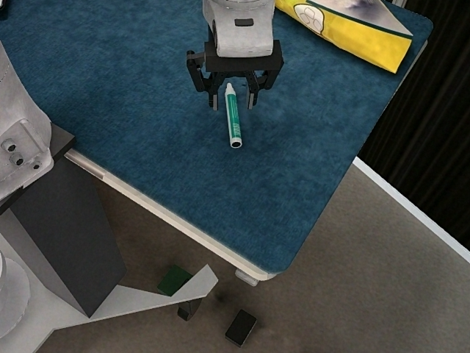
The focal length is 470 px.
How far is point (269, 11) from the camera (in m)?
0.542
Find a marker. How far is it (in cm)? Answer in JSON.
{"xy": [228, 95], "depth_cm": 75.0}
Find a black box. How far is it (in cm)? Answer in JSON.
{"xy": [241, 326], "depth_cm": 125.6}
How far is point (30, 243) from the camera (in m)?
0.794
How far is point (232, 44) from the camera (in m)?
0.526
